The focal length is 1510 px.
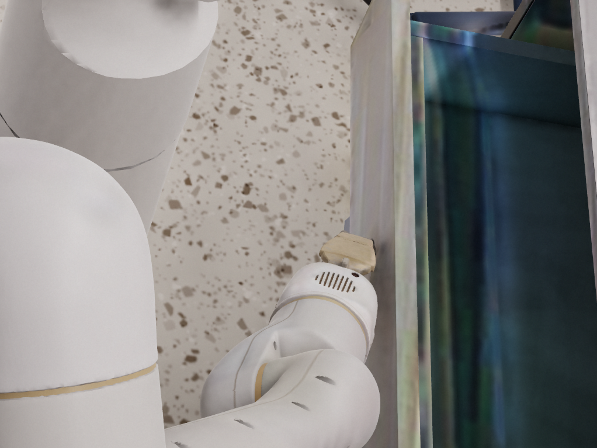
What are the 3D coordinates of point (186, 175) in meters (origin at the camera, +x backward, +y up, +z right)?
(-2.094, 0.067, -0.156)

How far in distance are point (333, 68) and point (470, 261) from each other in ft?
2.929

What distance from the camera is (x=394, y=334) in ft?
4.020

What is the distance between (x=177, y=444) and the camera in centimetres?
82.8

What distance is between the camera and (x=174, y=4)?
969mm

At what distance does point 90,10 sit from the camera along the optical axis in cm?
93.2

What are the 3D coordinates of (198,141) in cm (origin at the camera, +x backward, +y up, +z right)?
(-212.8, 11.6, -14.1)

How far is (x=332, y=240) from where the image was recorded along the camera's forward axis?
4.155 ft

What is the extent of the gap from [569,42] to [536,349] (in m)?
0.321

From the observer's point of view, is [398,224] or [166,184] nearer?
[398,224]

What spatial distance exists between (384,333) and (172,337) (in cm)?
74.7

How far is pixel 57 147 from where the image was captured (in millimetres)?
728

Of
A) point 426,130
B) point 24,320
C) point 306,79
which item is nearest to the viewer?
point 24,320

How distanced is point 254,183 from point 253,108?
129mm

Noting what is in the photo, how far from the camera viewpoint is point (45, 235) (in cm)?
67.3

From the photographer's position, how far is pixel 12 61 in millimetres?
986

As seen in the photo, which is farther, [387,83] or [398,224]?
[387,83]

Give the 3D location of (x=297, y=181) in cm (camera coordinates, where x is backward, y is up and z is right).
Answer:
(-213.6, 6.0, -0.1)

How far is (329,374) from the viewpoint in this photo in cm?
103.0

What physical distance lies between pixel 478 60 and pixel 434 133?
87 mm

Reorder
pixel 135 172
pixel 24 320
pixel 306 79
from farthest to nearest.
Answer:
pixel 306 79, pixel 135 172, pixel 24 320

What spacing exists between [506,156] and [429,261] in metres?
0.159
